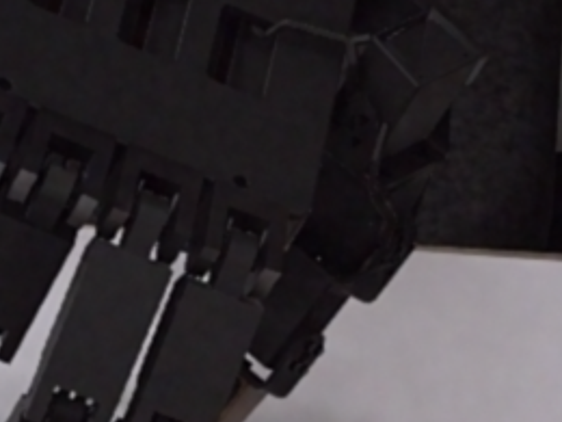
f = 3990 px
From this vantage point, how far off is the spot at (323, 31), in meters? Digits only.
1.26

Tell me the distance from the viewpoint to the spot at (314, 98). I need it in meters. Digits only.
1.25

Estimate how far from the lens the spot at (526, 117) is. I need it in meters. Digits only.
1.78

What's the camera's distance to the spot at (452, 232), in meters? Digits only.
1.74

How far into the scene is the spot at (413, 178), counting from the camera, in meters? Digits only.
1.30

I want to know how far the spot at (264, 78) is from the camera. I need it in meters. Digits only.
1.26

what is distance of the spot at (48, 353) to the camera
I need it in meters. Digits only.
1.20

